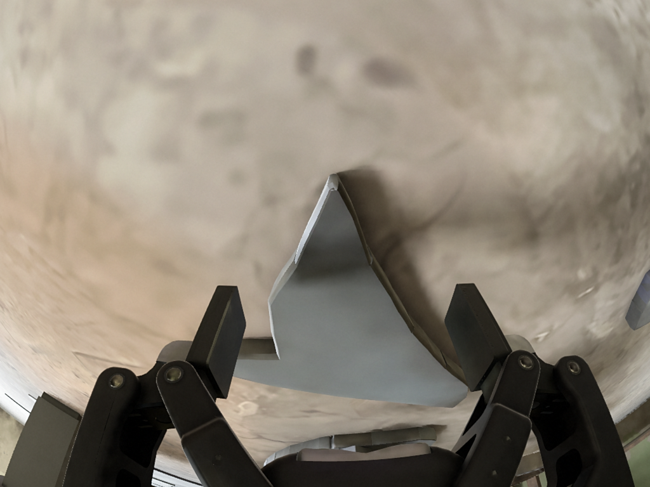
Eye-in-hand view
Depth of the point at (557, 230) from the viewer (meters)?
0.136 m

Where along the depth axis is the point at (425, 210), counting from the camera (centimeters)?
13.1 cm

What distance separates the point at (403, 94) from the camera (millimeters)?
101 mm

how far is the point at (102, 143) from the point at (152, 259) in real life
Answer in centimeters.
7.2 cm

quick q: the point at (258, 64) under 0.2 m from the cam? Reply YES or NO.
YES

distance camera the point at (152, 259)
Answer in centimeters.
14.8 cm

